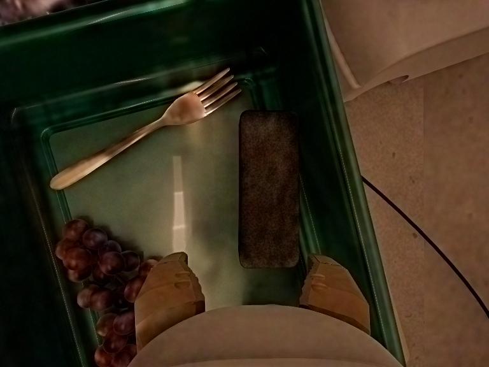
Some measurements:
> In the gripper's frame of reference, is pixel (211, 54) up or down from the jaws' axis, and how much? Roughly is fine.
6 in up
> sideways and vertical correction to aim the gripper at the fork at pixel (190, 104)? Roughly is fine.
2 in left; 5 in up
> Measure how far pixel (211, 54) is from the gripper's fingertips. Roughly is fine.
Roughly 7 in
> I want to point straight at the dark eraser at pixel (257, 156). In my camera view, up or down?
Up
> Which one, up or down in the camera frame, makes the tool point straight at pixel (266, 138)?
Up
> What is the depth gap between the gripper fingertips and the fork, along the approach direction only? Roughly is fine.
Roughly 2 in
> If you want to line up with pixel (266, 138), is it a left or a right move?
Right
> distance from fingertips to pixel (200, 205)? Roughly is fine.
Roughly 3 in
